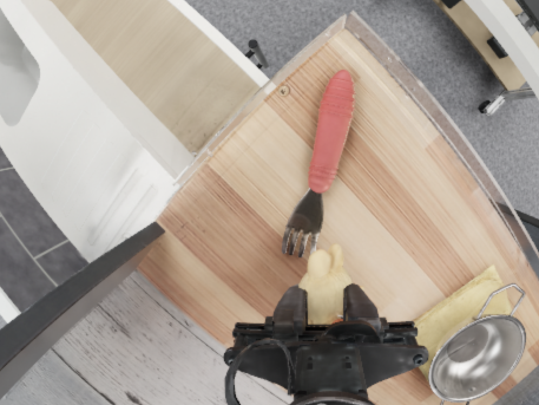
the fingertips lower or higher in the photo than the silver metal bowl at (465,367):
higher
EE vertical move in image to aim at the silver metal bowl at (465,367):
down
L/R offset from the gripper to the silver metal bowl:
14 cm right
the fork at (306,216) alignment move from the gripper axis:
1 cm left; 4 cm up
